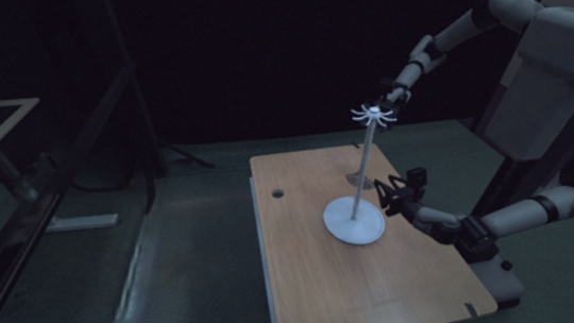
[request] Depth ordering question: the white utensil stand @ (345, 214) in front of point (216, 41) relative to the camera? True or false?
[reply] true
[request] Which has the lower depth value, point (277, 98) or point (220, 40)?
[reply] point (220, 40)
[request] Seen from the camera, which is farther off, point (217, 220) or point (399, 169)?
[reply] point (399, 169)
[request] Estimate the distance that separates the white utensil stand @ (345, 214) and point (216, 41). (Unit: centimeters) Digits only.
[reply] 130
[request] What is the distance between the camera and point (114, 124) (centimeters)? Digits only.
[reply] 187
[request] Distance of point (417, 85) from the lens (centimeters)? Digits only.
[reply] 213
